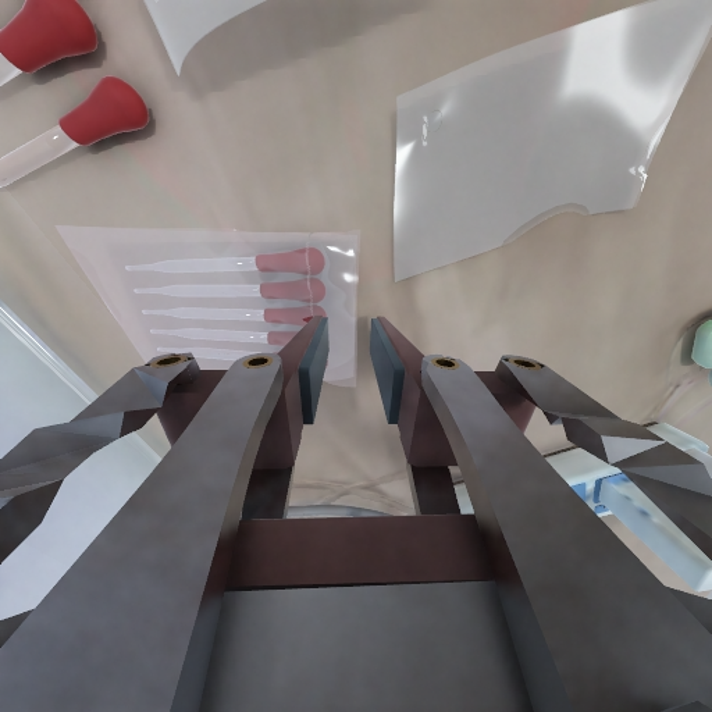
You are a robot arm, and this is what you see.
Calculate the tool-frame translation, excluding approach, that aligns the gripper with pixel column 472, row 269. right by 3.1 inches / up by 1.3 inches
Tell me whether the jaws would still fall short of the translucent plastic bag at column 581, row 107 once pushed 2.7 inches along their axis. nope
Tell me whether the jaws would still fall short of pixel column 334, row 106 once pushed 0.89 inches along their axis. yep
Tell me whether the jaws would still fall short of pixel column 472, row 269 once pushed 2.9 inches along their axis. nope
